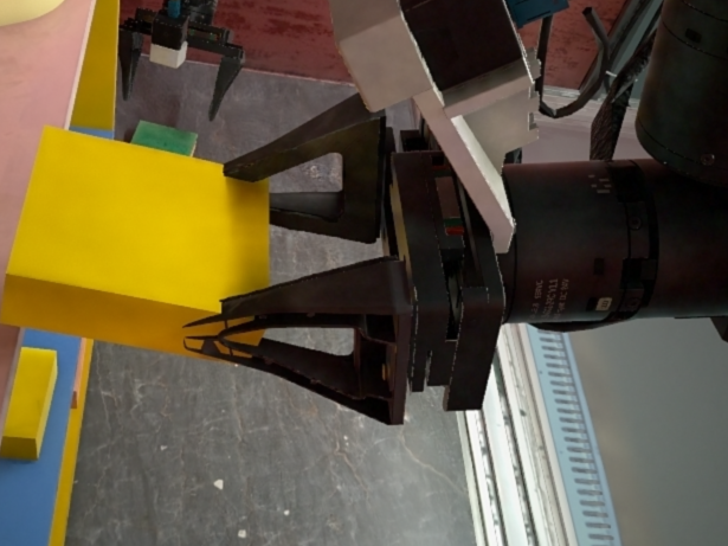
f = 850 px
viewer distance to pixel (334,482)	76.6 cm
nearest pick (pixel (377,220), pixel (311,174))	pixel (377,220)
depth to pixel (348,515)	74.9 cm
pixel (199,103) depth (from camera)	105.5 cm
